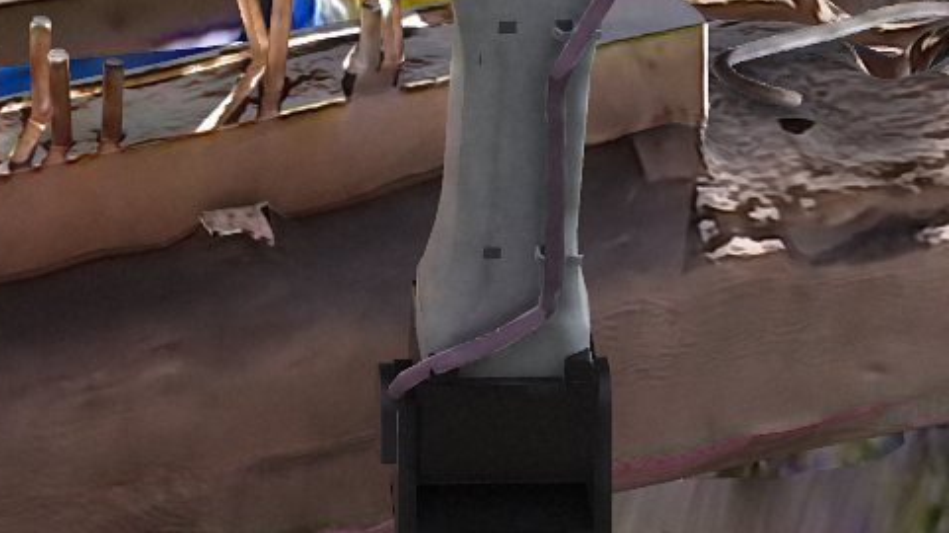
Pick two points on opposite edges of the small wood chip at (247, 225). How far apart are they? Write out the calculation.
Actual size: about 2.7 cm
Endpoints: (209, 231), (269, 223)
Apparent size = sqrt((269 - 209)^2 + (231 - 223)^2) = 61 px
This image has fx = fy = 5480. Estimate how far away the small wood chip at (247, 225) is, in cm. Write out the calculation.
Distance = focal length * actual size / apparent size = 5480 * 2.7 / 61 = 242.6 cm
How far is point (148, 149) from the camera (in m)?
2.351
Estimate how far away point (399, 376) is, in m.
2.069
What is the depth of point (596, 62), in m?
2.420
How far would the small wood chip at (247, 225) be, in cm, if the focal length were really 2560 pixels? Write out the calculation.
Distance = focal length * actual size / apparent size = 2560 * 2.7 / 61 = 113.3 cm
